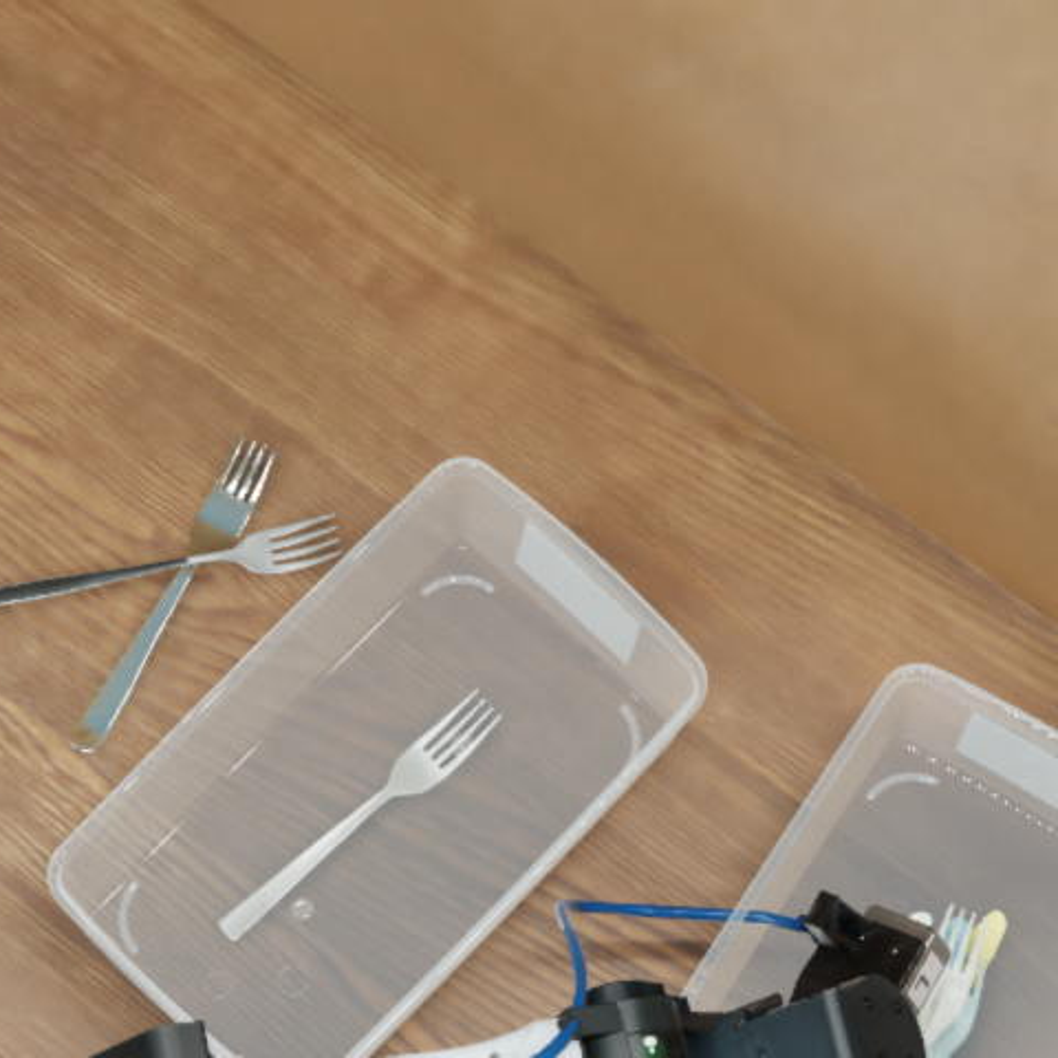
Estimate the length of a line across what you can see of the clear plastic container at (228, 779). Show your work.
Real span ≈ 32.2 cm
Opposite edges: (160, 1007), (599, 556)
Span in the image = √((599 - 160)² + (1007 - 556)²) = 629 px
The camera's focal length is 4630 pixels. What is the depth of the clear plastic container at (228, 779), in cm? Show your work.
Depth = focal length · real span / span in the image = 4630 · 32.2 / 629 = 237.0 cm
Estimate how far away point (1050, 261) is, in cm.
206.1
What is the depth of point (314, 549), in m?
2.440
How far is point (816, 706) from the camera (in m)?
2.416
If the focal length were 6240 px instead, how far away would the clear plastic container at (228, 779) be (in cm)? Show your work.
Depth = focal length · real span / span in the image = 6240 · 32.2 / 629 = 319.4 cm
